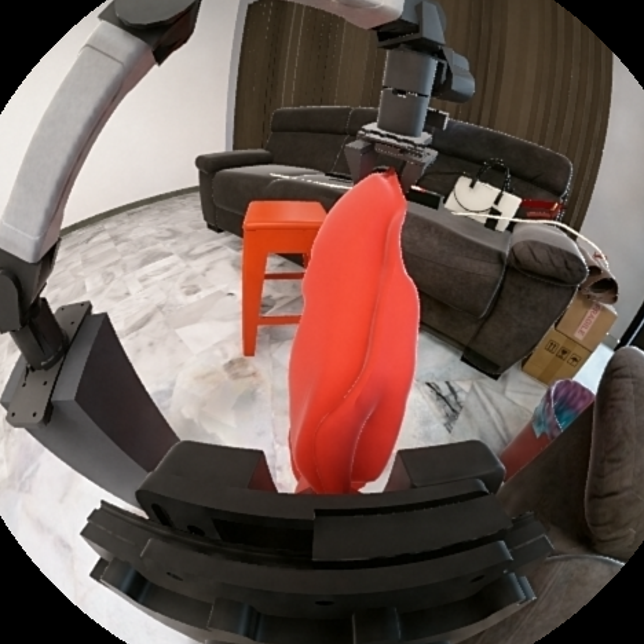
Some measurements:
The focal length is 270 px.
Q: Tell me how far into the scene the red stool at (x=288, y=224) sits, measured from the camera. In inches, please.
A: 26.2 in.
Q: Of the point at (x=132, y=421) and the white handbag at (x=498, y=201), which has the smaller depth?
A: I'd say the point at (x=132, y=421).
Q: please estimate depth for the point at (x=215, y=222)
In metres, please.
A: Roughly 1.693 m from the viewpoint.
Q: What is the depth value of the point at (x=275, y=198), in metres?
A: Roughly 1.179 m.
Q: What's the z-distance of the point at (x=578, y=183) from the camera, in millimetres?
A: It's roughly 869 mm from the lens.
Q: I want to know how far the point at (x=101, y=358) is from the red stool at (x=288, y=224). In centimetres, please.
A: The distance is about 55.0 cm.
